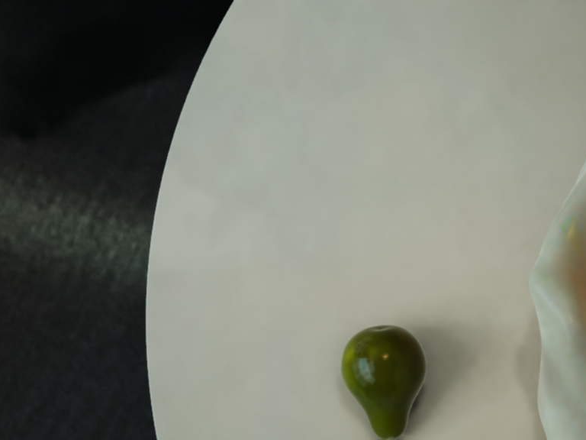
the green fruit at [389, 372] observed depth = 2.1 m
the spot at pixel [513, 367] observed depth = 2.2 m
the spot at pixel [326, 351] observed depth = 2.2 m
